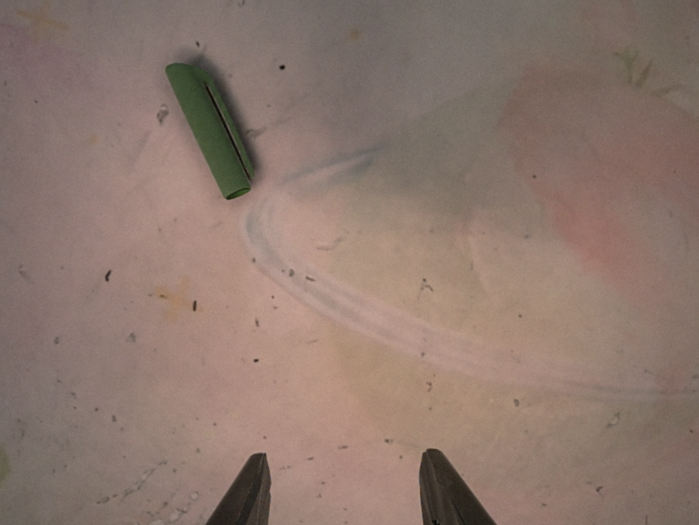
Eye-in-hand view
Is the green pen cap near (212, 127) less than 28 cm out from the lens?
(A) Yes (B) No
Answer:
A
Checking: how far is point (344, 443) from my camera right now?
(A) 18.2 cm (B) 11.2 cm (C) 29.6 cm
Answer:
A
Give the 3D distance separating point (314, 92) and the green pen cap near (212, 127).
(A) 7.6 cm (B) 4.7 cm
Answer:
B
the depth at point (314, 92)?
(A) 16.4 cm (B) 32.7 cm
Answer:
A
What's the depth of point (536, 53) in this frame?
(A) 26.4 cm (B) 42.8 cm (C) 16.2 cm
Answer:
C
How far away from the viewer does point (548, 85) sit?
(A) 16.4 cm (B) 35.3 cm (C) 24.1 cm (D) 11.2 cm
Answer:
A
